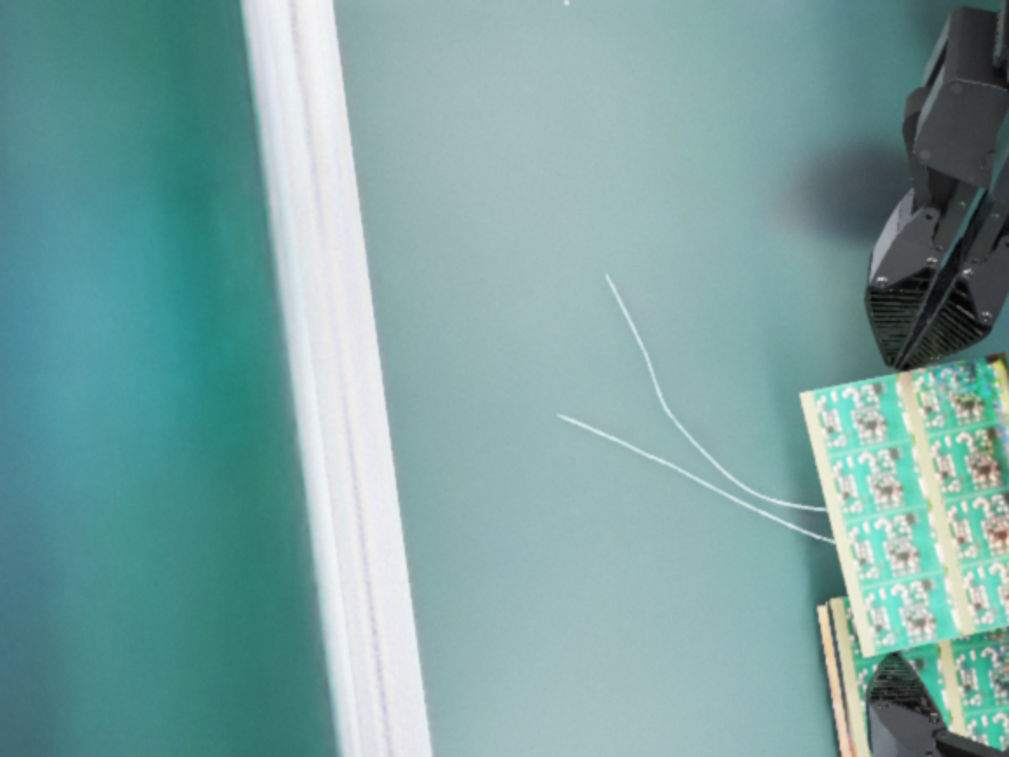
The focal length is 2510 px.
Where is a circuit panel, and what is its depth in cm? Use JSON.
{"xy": [927, 562], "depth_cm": 111.7}
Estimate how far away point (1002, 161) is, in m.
0.91
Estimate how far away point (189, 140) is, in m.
1.19
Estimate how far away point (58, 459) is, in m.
1.15
